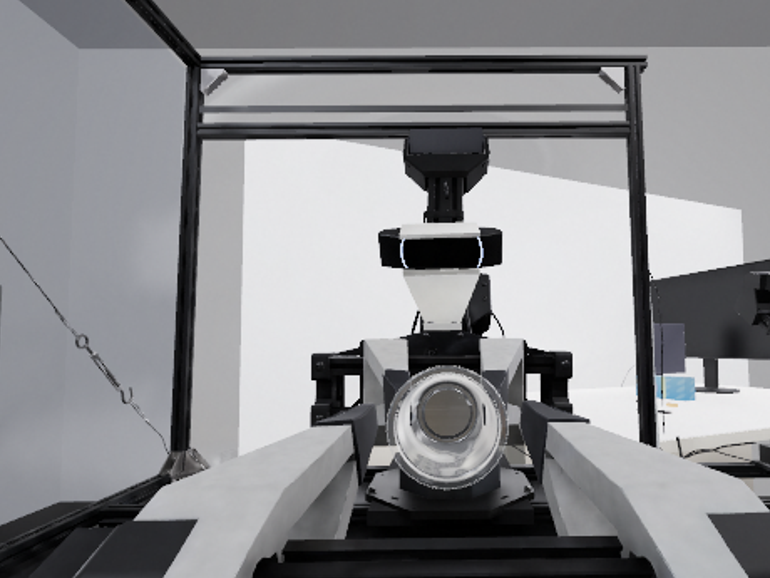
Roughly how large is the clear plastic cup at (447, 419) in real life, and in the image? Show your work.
True size ≈ 4.4 cm
Opposite edges: (447, 365), (447, 488)
Size in pixels = 488 − 365 = 123 px
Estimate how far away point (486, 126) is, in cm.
71.4
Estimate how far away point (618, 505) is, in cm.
8.5
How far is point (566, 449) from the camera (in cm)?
11.5
